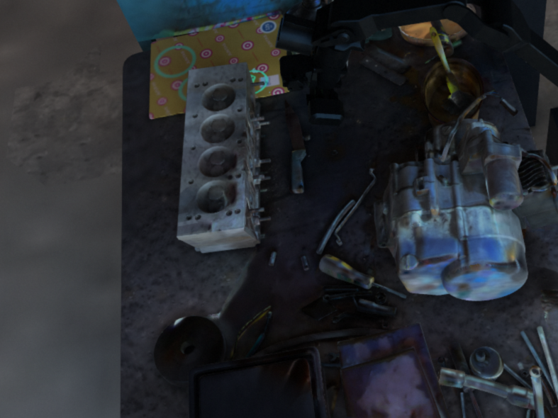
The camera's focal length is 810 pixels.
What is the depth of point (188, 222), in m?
1.395
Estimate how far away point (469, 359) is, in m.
1.283
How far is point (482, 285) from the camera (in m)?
1.291
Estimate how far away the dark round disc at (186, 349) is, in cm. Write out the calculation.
Physical span ≈ 12.0 cm
Edges: (157, 370), (218, 327)
Span in pixels = √((218 - 157)² + (370 - 327)²) = 75 px
Distance = focal length × physical span / span in pixels = 810 × 12.0 / 75 = 129.6 cm
